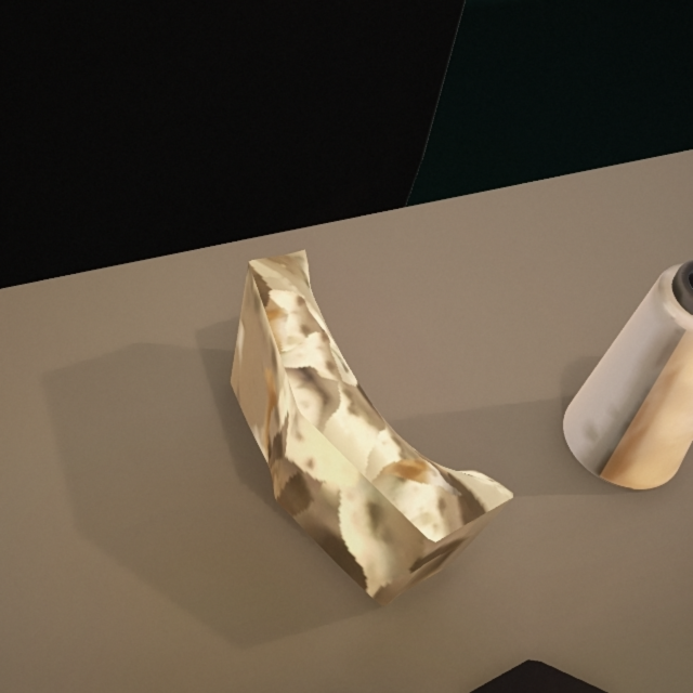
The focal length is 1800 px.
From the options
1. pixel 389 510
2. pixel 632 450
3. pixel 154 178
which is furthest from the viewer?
pixel 154 178

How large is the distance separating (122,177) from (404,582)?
437 mm

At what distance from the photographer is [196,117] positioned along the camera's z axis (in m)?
1.075

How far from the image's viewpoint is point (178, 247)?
45.25 inches

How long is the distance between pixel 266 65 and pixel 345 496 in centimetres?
42.8

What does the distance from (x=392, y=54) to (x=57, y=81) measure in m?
0.225

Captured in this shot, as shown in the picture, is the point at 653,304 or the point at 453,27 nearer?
the point at 653,304

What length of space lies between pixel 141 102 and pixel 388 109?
18.2 cm

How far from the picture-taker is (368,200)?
120.9 centimetres

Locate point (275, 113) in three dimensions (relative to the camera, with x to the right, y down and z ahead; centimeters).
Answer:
(-4.4, -14.3, 110.5)

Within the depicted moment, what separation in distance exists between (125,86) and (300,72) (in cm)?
11.8

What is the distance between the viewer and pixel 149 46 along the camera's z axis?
1.018m

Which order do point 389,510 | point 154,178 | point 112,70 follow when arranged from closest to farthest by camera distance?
point 389,510, point 112,70, point 154,178

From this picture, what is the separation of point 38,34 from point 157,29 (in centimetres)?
7.3

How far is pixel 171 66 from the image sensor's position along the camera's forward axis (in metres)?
1.037

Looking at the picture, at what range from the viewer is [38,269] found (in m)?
1.100

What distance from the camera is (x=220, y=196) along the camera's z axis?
3.713ft

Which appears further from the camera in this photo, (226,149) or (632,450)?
(226,149)

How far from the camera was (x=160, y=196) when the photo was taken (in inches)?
43.52

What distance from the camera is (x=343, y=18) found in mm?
1079

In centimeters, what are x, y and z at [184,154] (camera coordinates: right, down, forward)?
(-9.8, -11.6, 109.1)

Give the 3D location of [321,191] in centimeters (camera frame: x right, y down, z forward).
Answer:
(-1.7, -10.2, 117.7)

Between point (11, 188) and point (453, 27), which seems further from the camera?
point (453, 27)
